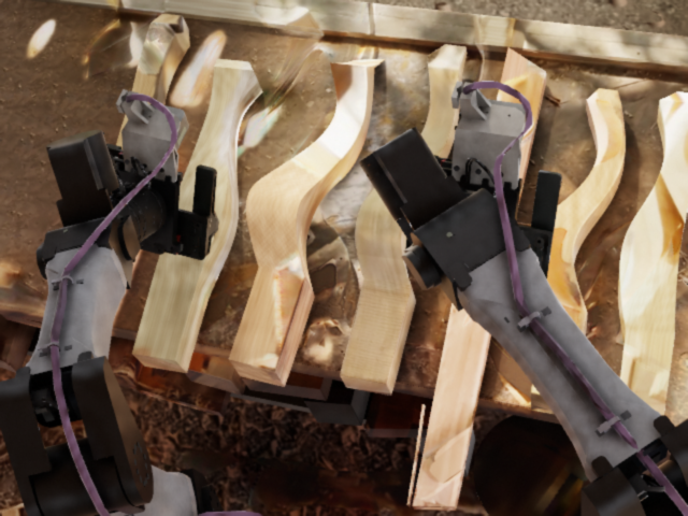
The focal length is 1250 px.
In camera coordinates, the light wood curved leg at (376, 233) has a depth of 1.41 m.
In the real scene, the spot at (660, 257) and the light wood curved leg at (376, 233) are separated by 0.31 m, point to point.
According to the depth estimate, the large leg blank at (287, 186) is 1.44 m from the camera.
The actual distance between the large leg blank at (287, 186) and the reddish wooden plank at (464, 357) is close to 0.28 m.
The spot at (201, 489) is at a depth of 1.24 m.
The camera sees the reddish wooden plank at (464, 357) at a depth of 1.38 m.
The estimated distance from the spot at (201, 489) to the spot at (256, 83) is 0.55 m.
